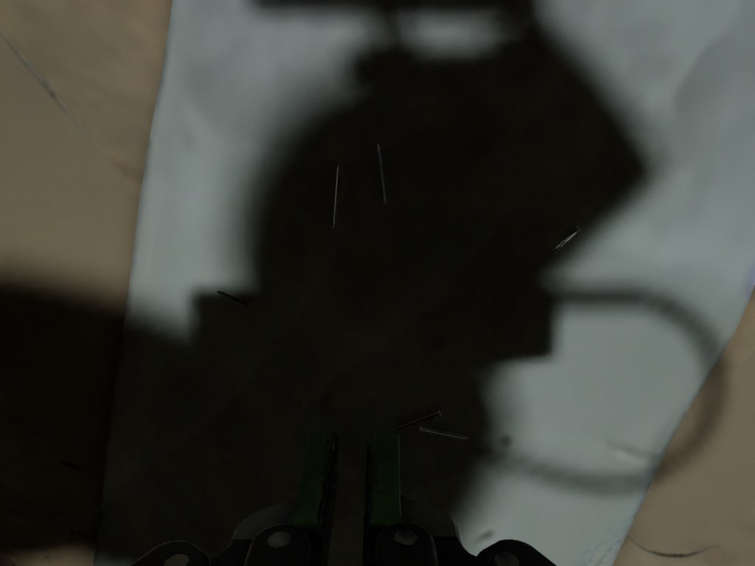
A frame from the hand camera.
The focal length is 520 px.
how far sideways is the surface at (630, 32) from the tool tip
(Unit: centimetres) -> Right by 9.6 centimetres
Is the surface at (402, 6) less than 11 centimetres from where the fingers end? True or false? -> False
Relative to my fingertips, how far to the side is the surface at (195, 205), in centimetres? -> Left by 6.3 centimetres
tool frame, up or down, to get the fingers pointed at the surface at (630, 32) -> Up
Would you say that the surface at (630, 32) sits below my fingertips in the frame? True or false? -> False
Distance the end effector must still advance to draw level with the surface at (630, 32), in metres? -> Around 0.070 metres
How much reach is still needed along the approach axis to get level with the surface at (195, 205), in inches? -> Around 2.8 inches
